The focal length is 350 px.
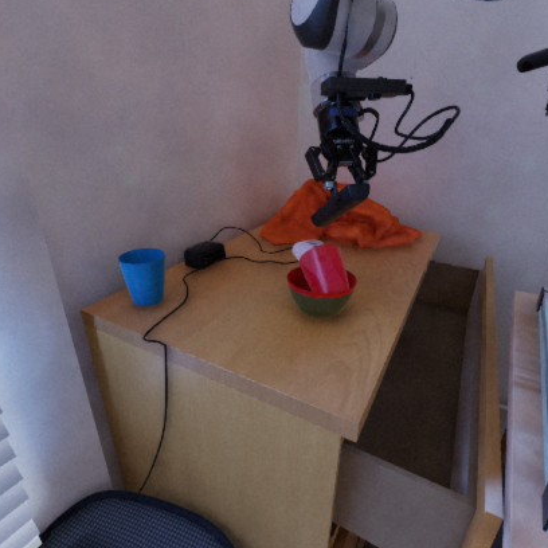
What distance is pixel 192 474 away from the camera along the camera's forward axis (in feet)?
1.991

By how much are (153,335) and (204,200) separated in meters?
0.441

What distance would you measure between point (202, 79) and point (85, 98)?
0.972 ft

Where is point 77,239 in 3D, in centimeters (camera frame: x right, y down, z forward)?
(-34.6, -6.1, 60.8)

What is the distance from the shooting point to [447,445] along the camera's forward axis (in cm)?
61.6

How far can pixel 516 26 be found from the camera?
2.741 ft

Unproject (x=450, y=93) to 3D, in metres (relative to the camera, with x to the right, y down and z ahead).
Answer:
(0.485, -0.499, 0.949)

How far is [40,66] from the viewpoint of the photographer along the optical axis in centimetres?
50.4

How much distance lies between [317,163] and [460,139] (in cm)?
60.3

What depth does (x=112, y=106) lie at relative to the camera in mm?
609

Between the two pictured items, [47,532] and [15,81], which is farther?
[47,532]

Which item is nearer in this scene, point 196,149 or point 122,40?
point 122,40

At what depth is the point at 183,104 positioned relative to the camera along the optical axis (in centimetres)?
74.5

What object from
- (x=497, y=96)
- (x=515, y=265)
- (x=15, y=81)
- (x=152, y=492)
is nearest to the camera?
(x=15, y=81)

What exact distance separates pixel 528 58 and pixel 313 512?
0.949 metres

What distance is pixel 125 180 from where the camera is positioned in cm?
66.5

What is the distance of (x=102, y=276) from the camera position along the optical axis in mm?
668
